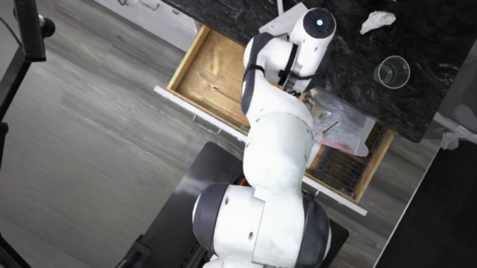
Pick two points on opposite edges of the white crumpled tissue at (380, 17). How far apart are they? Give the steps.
Physical size ≈ 10.2 cm
Endpoints: (362, 24), (393, 13)
Size in pixels = sqrt((393 - 362)^2 + (24 - 13)^2) = 33 px
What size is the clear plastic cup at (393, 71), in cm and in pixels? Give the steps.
Physical size ≈ 9.8 cm
Endpoints: (382, 83), (405, 60)
Size in pixels = sqrt((405 - 382)^2 + (83 - 60)^2) = 33 px
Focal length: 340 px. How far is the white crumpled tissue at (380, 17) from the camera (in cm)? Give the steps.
Depth = focal length * physical size / size in pixels = 340 * 10.2 / 33 = 105.1 cm
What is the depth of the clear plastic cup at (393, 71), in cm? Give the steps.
Depth = focal length * physical size / size in pixels = 340 * 9.8 / 33 = 101.0 cm
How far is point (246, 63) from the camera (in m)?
0.740
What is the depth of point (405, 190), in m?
1.962
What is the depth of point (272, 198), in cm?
51.2
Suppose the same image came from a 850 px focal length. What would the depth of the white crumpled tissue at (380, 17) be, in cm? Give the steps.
Depth = focal length * physical size / size in pixels = 850 * 10.2 / 33 = 262.7 cm
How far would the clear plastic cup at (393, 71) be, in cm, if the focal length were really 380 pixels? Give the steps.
Depth = focal length * physical size / size in pixels = 380 * 9.8 / 33 = 112.8 cm
